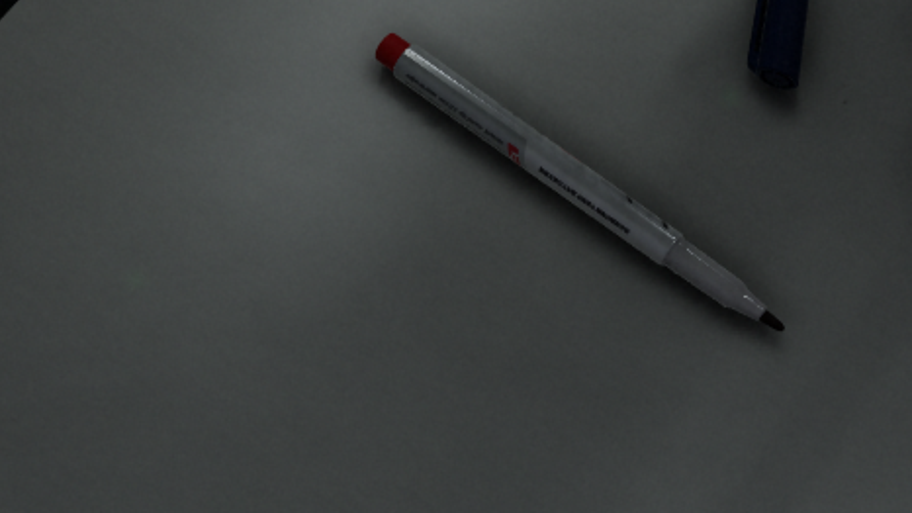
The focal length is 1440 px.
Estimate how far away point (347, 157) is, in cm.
40.5
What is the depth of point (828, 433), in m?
0.376
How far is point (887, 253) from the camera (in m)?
0.390
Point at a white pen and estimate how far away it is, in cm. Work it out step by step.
Position in the image: (470, 110)
Opposite edges: (381, 43), (784, 330)
Apparent span = √((784 − 381)² + (330 − 43)²) = 495 px
Actual span ≈ 13.6 cm
Depth = focal length × actual span / apparent span = 1440 × 13.6 / 495 = 39.6 cm
